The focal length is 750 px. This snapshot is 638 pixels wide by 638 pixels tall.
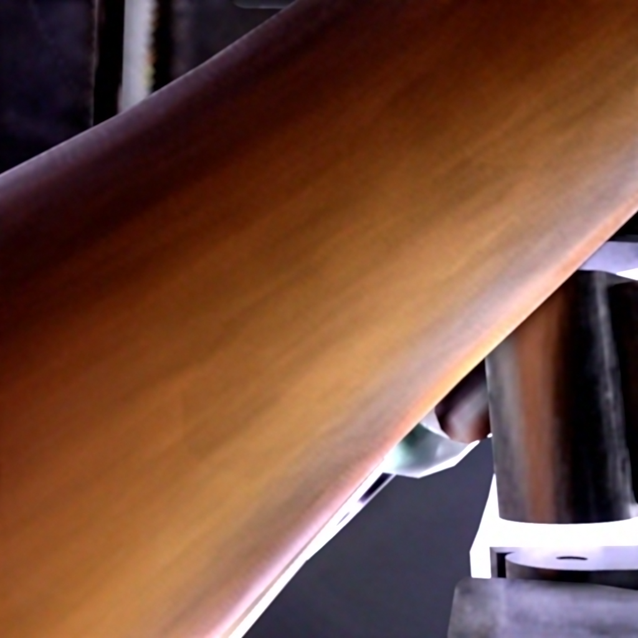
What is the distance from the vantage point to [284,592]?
18.3 centimetres

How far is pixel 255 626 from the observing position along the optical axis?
0.595 ft

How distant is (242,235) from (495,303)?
1.8 cm

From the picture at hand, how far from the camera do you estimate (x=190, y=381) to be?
0.127 feet

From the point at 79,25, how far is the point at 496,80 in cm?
7.7

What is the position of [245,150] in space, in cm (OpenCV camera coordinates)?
(-0.4, -0.9, 4.1)

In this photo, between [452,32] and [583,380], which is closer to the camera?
[452,32]

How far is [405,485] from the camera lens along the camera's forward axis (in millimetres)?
192

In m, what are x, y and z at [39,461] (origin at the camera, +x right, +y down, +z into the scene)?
(-0.013, 0.007, 0.036)

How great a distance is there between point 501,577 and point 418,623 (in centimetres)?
13.6

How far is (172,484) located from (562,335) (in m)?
0.04

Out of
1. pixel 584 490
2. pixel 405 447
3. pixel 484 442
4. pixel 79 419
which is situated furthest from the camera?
pixel 484 442

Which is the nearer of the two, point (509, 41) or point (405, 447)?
point (509, 41)

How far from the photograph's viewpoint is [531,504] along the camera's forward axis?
2.65 inches

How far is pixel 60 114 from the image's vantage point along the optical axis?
103mm

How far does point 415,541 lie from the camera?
0.643ft

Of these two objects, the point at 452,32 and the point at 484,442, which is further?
the point at 484,442

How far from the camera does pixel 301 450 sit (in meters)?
0.04

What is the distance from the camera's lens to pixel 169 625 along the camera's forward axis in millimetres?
41

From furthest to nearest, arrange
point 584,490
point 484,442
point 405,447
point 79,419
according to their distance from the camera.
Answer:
point 484,442
point 405,447
point 584,490
point 79,419

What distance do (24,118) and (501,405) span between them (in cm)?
7.4

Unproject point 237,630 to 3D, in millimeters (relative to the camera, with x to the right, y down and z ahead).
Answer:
(-9, 34, 81)
